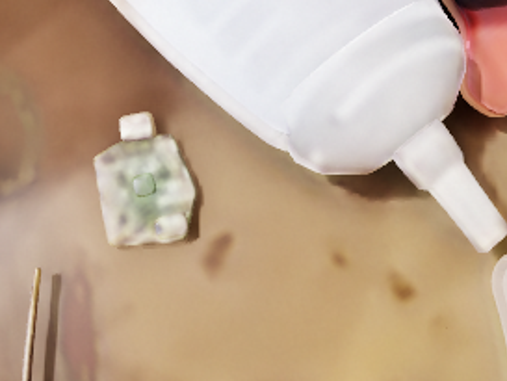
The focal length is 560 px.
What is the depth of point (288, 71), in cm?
10.5
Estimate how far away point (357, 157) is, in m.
0.103
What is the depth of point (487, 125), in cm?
13.1
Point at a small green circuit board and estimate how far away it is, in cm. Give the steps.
Position in the image: (134, 214)
Edge pixels: (133, 113), (156, 243)
Size in the image = sqrt((156 - 133)**2 + (243 - 113)**2) = 132 px
Real size ~ 2.9 cm
Depth = focal length * real size / size in the image = 560 * 2.9 / 132 = 12.3 cm
